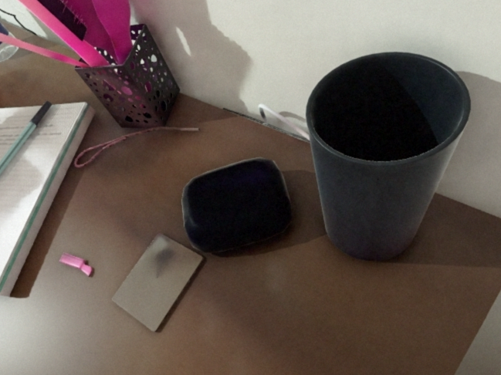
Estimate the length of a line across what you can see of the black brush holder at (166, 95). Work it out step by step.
Actual span ~ 9.7 cm
Opposite edges: (103, 105), (166, 63)
Apparent span = sqrt((166 - 103)**2 + (105 - 63)**2) = 76 px
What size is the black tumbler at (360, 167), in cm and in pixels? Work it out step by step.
Actual span ~ 15.0 cm
Opposite edges: (329, 237), (414, 53)
Apparent span = sqrt((414 - 329)**2 + (237 - 53)**2) = 203 px
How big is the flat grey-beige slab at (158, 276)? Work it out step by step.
Actual span ~ 8.4 cm
Opposite edges: (133, 316), (180, 243)
Apparent span = sqrt((180 - 133)**2 + (316 - 243)**2) = 87 px
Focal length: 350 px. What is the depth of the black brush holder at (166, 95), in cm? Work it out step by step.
Distance from the camera = focal length * actual span / apparent span = 350 * 9.7 / 76 = 44.7 cm
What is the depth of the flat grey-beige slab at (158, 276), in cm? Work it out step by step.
Distance from the camera = focal length * actual span / apparent span = 350 * 8.4 / 87 = 33.8 cm
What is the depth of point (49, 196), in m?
0.449
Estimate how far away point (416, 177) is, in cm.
18.8
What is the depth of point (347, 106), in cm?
24.7
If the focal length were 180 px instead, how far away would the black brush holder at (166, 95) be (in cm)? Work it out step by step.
Distance from the camera = focal length * actual span / apparent span = 180 * 9.7 / 76 = 23.0 cm
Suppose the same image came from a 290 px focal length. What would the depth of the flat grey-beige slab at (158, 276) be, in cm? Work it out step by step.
Distance from the camera = focal length * actual span / apparent span = 290 * 8.4 / 87 = 28.0 cm
